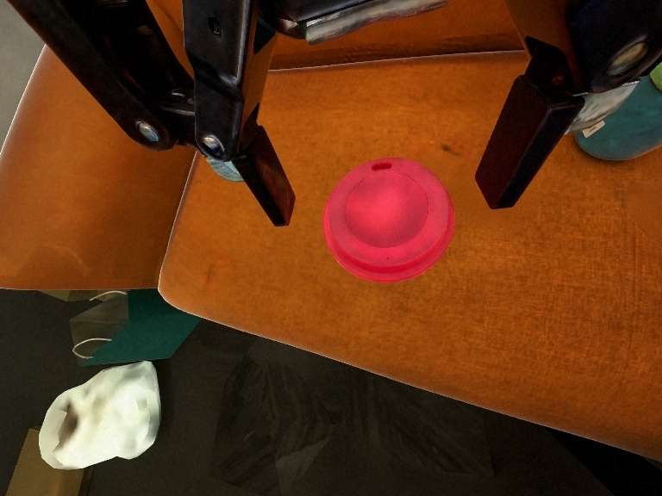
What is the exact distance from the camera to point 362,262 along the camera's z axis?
13.1cm

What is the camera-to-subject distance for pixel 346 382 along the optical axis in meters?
0.717

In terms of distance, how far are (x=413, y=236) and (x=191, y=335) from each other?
1099 mm

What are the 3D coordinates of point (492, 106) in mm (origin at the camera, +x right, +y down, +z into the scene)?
(245, -215, 302)

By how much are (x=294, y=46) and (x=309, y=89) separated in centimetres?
7.7

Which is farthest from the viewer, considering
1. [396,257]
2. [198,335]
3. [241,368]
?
[198,335]

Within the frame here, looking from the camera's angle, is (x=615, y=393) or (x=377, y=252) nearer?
(x=377, y=252)

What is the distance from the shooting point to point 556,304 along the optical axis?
0.814ft

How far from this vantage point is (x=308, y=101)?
1.258ft

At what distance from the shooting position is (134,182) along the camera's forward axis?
0.369 meters

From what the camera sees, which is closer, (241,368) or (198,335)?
(241,368)

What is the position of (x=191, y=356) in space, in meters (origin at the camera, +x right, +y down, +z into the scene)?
(-0.616, 0.479, 0.883)

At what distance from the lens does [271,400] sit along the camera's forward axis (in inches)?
30.54

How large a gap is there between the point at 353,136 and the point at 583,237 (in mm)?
345

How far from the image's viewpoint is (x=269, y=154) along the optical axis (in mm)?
82

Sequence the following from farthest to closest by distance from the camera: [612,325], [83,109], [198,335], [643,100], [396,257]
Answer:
1. [198,335]
2. [83,109]
3. [612,325]
4. [643,100]
5. [396,257]

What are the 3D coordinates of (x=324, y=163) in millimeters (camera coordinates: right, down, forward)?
(-11, -149, 351)

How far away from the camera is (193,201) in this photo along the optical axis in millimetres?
393

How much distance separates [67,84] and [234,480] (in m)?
1.250

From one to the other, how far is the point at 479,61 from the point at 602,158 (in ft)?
0.741

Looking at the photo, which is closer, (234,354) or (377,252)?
(377,252)

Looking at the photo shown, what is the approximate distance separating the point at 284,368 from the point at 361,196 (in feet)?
2.746

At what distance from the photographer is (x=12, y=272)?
0.946 ft
